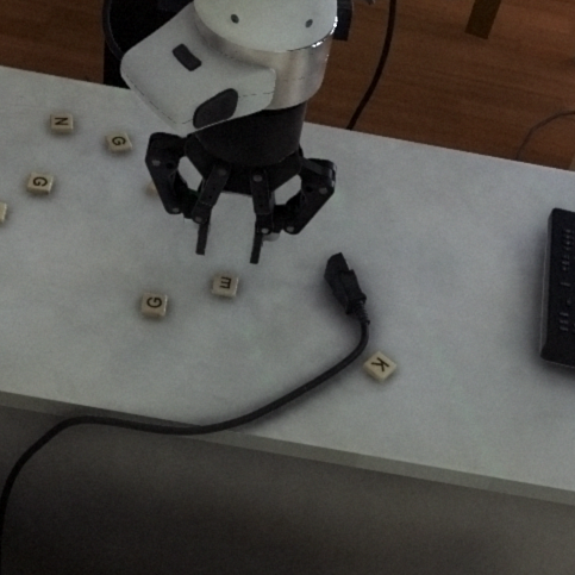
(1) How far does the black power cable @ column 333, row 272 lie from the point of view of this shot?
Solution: 867mm.
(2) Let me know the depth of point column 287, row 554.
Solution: 919mm.
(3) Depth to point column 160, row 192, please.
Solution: 787mm.
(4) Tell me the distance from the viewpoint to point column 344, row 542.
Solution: 894mm.
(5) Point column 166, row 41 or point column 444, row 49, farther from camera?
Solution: Point column 444, row 49.
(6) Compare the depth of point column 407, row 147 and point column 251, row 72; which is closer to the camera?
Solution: Point column 251, row 72.
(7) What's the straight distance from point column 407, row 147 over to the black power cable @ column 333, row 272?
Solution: 202mm.
